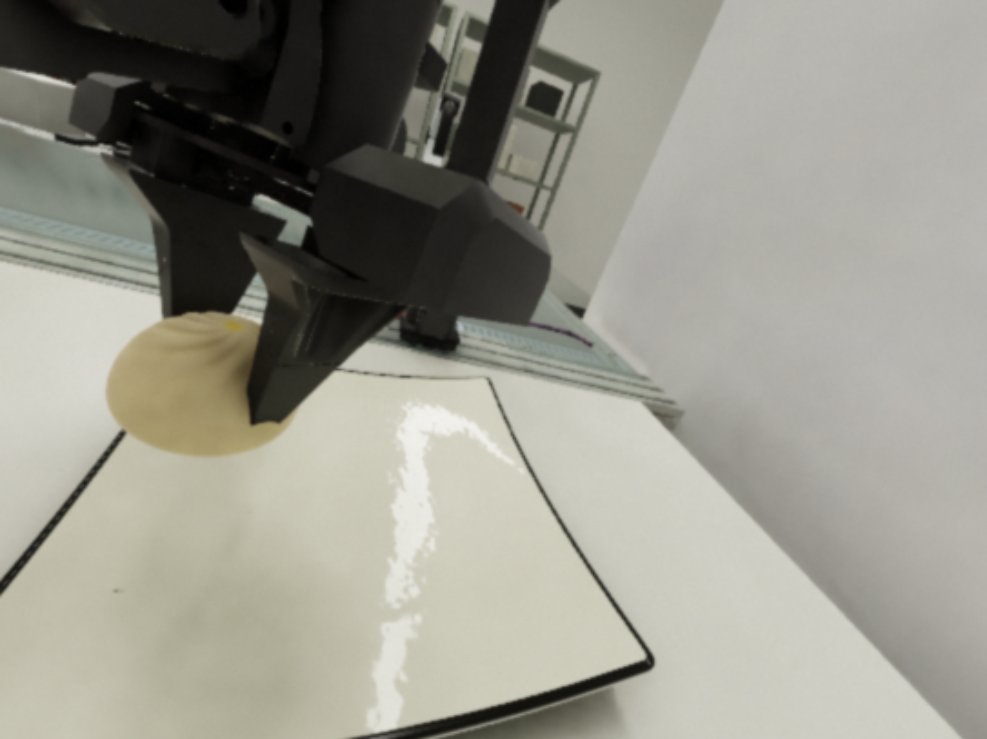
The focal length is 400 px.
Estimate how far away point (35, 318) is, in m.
0.27
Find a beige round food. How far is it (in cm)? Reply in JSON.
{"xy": [191, 393], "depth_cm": 12.6}
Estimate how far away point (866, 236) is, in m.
0.34
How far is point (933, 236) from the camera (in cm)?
30.1
